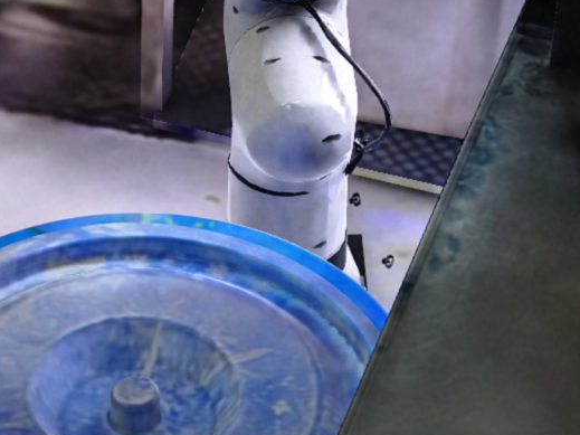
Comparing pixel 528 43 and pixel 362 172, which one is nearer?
pixel 528 43

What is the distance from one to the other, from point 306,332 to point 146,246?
0.536 feet

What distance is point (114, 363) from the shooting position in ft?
7.951

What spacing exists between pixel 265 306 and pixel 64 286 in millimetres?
157

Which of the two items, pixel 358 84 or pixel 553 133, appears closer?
pixel 553 133

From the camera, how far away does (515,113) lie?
211.5 centimetres

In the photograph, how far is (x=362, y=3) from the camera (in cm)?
317.1

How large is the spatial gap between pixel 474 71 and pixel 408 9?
97 mm

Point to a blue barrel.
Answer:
(361, 300)

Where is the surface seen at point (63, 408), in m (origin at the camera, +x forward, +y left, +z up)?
(2.389, 0.171, -0.144)

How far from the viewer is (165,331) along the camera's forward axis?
7.941ft

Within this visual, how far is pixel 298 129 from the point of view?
2.706m

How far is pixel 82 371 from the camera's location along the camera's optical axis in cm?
241.3

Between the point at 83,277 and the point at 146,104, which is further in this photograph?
the point at 146,104

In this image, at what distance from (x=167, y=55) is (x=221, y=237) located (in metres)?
0.768

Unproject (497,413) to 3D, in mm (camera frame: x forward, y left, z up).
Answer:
(1901, -125, -118)

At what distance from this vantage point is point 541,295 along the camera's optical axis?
198.1 centimetres

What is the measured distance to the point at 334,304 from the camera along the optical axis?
8.051 feet
